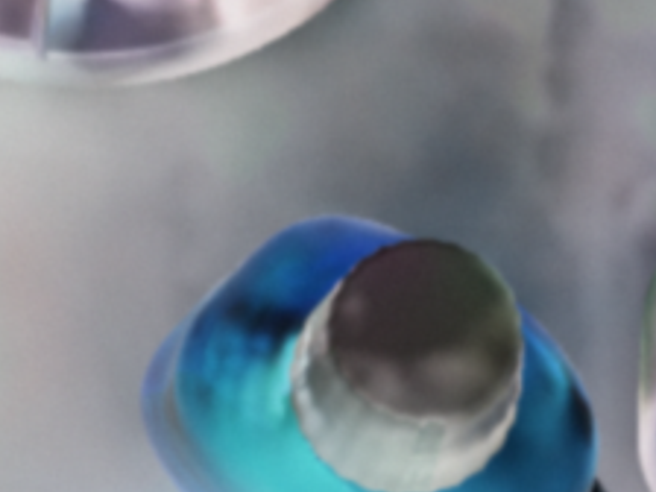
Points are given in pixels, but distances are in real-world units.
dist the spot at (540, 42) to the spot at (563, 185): 28 millimeters
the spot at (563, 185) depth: 299 millimeters
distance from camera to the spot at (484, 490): 179 millimeters
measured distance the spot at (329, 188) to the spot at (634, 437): 68 millimeters
